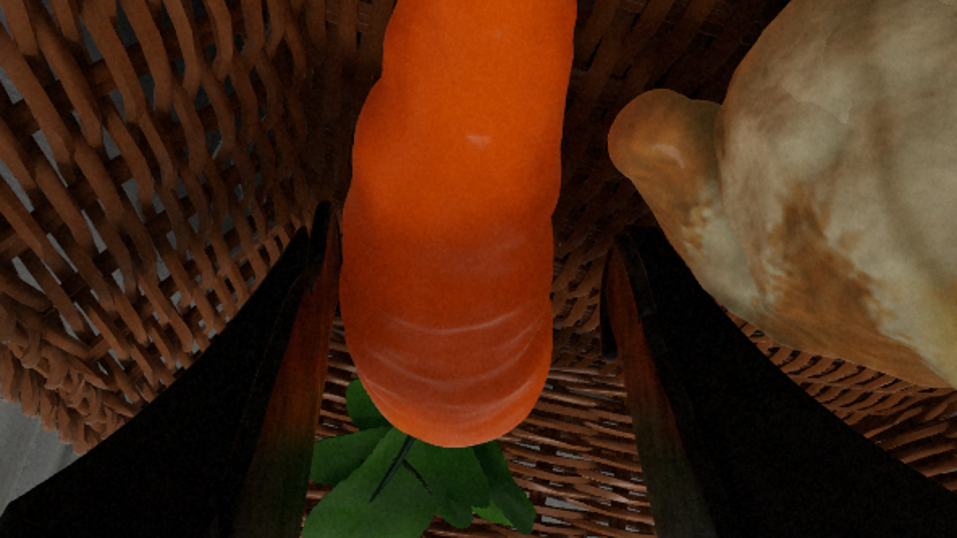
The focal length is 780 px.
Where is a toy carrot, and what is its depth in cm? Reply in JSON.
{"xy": [419, 151], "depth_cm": 9.4}
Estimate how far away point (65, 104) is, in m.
0.10
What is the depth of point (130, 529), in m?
0.07
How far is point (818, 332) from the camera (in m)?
0.08
